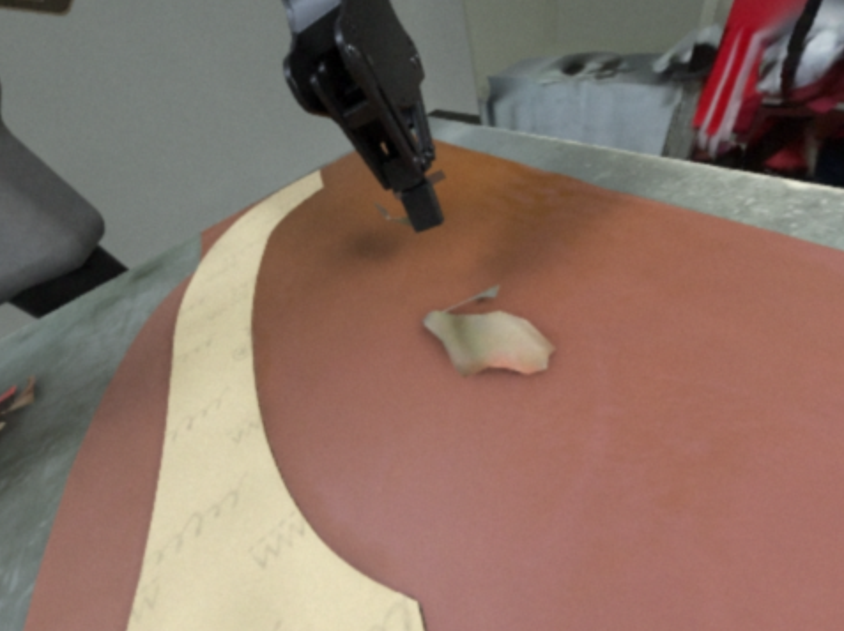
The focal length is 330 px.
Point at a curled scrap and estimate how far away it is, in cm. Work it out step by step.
Position in the image: (483, 342)
Opposite edges: (454, 365), (518, 318)
Size in pixels = √((518 − 454)² + (365 − 318)²) = 79 px
Physical size ≈ 4.0 cm
Depth = focal length × physical size / size in pixels = 330 × 4.0 / 79 = 16.7 cm
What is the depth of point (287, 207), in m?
0.377
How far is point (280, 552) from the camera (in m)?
0.136
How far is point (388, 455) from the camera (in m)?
0.152
